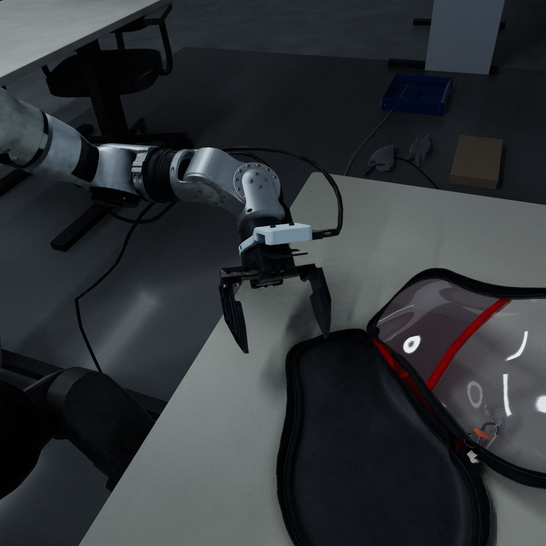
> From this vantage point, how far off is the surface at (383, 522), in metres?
Roughly 0.433 m from the viewpoint.
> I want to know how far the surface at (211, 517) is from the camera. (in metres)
That's 0.447 m.
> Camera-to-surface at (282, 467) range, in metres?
Close to 0.472 m.
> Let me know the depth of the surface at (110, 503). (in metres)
About 0.461 m from the camera.
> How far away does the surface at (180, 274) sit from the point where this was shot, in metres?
Depth: 1.893 m.
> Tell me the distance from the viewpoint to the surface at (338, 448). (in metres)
Its depth is about 0.486 m.
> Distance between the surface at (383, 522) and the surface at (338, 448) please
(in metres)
roughly 0.076 m
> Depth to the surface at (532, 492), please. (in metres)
It's roughly 0.447 m from the lens.
